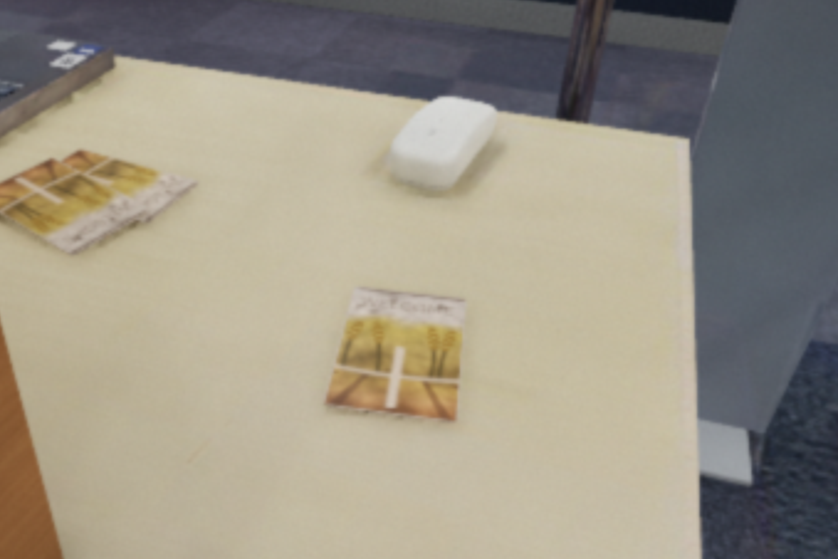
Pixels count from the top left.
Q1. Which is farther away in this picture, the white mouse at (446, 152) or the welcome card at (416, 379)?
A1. The white mouse.

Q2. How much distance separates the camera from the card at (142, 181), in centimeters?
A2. 48.2 centimeters.

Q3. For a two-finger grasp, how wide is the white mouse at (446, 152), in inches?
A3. 1.7 inches.

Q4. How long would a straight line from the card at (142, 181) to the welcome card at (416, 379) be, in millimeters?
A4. 224 millimeters.

